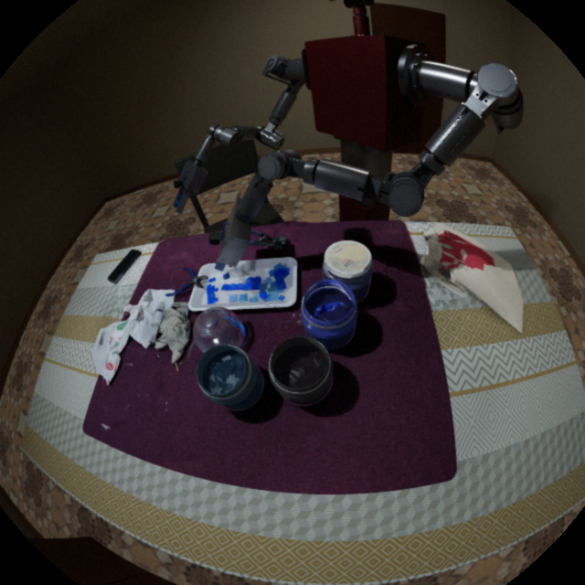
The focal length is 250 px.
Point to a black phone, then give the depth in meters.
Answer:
(130, 261), 0.787 meters

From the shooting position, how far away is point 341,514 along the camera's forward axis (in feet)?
1.003

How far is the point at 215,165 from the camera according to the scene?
1.179 meters

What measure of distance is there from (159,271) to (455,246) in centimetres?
87.6

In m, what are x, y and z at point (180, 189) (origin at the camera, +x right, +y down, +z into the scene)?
(-0.405, -0.372, 0.789)

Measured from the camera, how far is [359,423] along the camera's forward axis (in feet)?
1.325

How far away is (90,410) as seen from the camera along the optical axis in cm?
46.4

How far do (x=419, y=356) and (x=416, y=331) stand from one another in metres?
0.061

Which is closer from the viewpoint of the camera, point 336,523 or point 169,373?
point 336,523

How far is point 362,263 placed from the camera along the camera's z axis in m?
0.479

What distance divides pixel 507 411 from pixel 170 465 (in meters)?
0.711

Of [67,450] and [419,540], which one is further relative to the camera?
[67,450]

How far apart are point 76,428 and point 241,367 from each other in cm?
56.5

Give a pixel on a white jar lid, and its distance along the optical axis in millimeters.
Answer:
(347, 258), 493 millimeters

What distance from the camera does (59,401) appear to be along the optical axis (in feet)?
1.581

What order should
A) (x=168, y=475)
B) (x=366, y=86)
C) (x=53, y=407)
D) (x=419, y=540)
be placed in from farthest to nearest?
(x=53, y=407) → (x=366, y=86) → (x=168, y=475) → (x=419, y=540)

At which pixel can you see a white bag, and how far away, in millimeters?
(461,256), 519 millimeters

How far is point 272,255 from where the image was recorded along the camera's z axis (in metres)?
0.694

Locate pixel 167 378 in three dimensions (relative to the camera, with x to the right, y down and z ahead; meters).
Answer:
(-0.290, 0.201, 0.507)

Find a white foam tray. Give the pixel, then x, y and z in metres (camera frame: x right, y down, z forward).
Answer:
[241,271], at (-0.138, -0.058, 0.666)

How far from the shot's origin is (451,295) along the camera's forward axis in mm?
533

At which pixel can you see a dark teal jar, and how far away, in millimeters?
(218, 365), 437 millimeters
